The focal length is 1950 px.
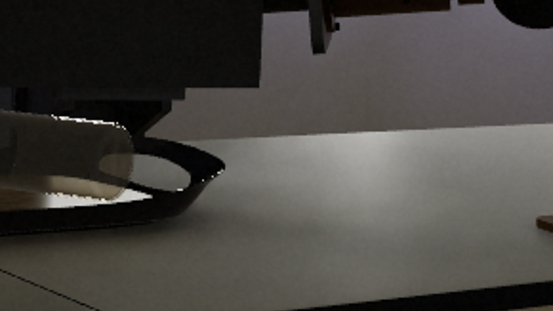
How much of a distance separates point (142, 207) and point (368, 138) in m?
0.640

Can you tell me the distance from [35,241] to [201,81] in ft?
2.835

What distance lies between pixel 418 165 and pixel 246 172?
0.194 m

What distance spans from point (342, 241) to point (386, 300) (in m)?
0.206

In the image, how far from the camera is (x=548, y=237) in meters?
1.558

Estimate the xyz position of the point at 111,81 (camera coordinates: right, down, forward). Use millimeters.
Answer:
(-191, -86, 2265)

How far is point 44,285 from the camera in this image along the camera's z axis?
1.304 meters

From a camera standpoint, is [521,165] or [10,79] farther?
[10,79]

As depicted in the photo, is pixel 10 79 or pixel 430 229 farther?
pixel 10 79

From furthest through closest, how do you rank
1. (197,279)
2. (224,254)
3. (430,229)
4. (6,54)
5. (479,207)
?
(6,54) > (479,207) > (430,229) > (224,254) > (197,279)

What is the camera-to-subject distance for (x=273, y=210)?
5.347ft

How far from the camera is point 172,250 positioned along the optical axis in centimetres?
144.0

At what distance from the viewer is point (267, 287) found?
1327 millimetres

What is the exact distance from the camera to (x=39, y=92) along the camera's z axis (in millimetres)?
2392

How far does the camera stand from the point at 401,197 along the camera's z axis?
1.726m

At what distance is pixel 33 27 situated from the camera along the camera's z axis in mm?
2224

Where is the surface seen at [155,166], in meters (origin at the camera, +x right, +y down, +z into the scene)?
(-0.114, 0.011, 1.844)

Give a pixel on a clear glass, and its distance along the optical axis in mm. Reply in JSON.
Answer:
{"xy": [29, 157], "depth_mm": 1597}
